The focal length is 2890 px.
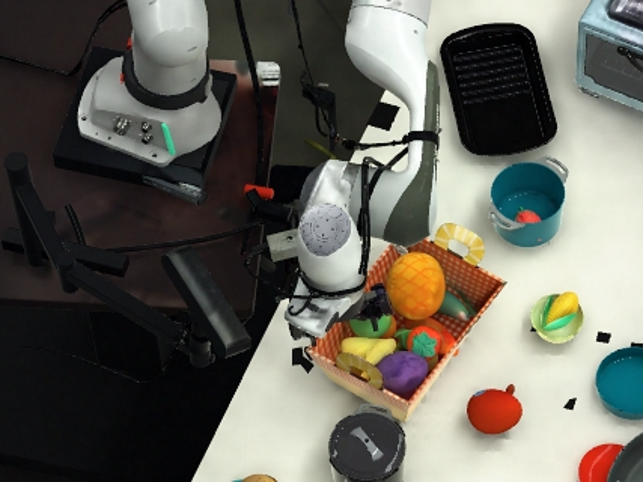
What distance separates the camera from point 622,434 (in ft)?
13.99

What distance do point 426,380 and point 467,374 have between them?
0.437ft

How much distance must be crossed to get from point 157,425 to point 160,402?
4.5 centimetres

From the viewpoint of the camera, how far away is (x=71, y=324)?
5.15 metres

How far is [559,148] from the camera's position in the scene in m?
4.55

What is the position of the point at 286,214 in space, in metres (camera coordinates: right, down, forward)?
(-0.053, -0.040, 4.429)

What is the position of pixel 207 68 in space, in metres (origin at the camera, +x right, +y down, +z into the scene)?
(-0.175, -0.263, 4.410)

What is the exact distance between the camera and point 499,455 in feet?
13.96

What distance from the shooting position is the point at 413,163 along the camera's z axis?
12.994 ft

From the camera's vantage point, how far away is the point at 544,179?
4.46m

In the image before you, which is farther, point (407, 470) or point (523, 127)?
point (523, 127)

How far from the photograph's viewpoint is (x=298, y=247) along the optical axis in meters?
3.91

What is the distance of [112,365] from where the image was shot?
5.09 meters

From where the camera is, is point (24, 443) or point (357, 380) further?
point (24, 443)

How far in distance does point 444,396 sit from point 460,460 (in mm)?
109

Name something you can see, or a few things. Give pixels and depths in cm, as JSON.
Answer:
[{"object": "black baking tray", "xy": [499, 119], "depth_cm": 457.9}, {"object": "teal frying pan", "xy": [631, 386], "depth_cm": 430.5}, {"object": "orange toy pineapple", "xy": [422, 289], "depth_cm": 427.2}, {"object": "light blue toaster oven", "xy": [621, 59], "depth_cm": 445.3}, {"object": "teal pot", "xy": [526, 189], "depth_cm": 449.3}, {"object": "dark saucepan lid", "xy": [368, 454], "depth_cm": 415.6}]

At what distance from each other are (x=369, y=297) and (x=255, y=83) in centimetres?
59.9

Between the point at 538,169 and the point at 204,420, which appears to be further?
the point at 204,420
